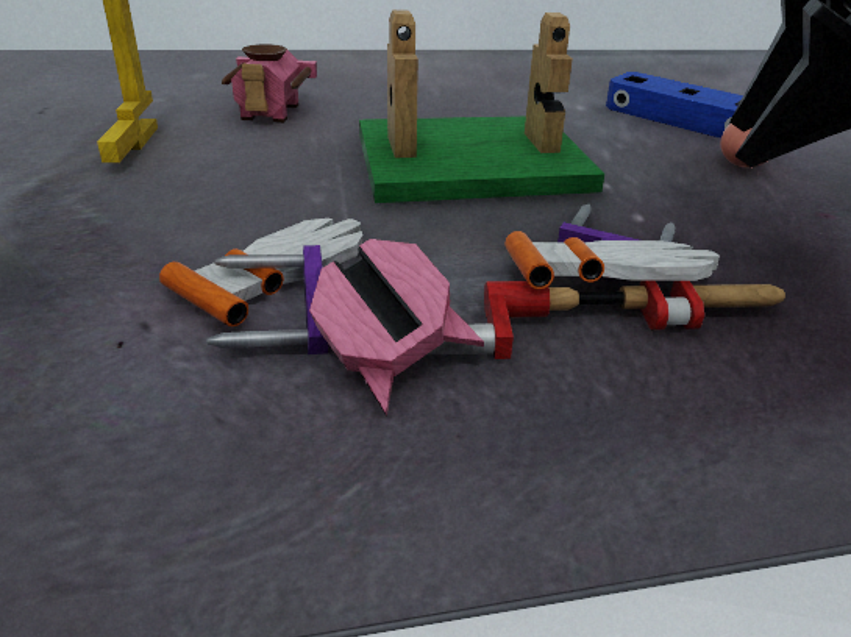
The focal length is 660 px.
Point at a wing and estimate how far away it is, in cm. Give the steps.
Position in the image: (600, 253)
Endpoints: (512, 258), (711, 272)
Apparent span = √((711 − 512)² + (272 − 258)²) = 199 px
Real span ≈ 10.6 cm
Depth = focal length × real span ÷ apparent span = 660 × 10.6 ÷ 199 = 35.2 cm
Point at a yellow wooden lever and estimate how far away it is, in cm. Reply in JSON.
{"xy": [131, 133], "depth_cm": 49.0}
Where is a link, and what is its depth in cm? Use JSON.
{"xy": [313, 270], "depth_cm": 33.5}
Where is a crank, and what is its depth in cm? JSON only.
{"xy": [686, 314], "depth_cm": 33.2}
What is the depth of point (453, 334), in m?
0.289
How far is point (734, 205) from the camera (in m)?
0.480
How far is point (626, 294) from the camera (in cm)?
34.1
